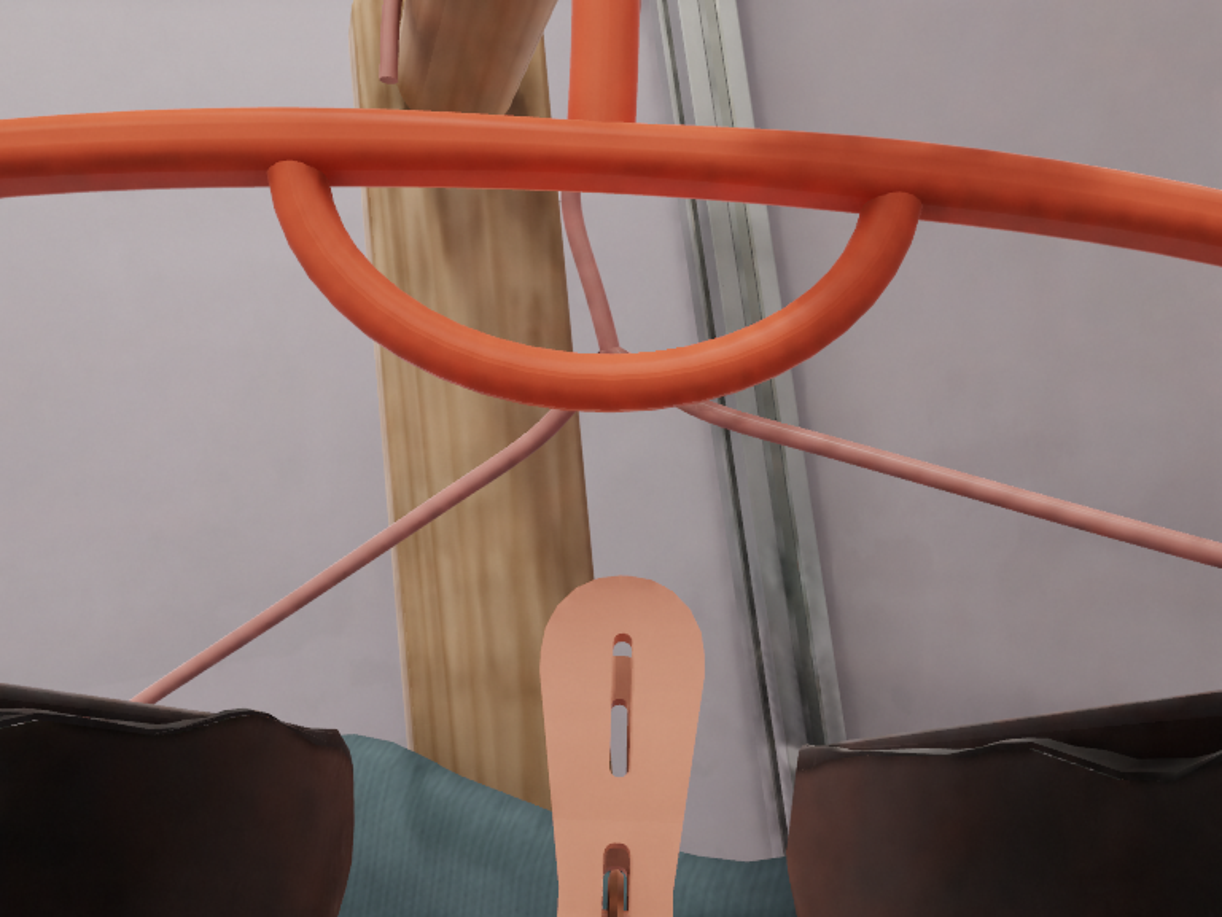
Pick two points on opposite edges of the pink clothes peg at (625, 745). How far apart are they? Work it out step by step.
Actual size: about 1.5 cm
Edges: (546, 745), (693, 745)
Size in the image = 693 - 546 = 147 px
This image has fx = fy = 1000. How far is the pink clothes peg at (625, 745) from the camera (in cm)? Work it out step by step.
Depth = focal length * actual size / size in the image = 1000 * 1.5 / 147 = 10.2 cm
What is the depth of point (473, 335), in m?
0.095
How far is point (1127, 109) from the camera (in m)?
0.275
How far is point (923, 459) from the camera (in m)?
0.375
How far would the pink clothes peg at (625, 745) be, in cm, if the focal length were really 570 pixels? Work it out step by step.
Depth = focal length * actual size / size in the image = 570 * 1.5 / 147 = 5.8 cm
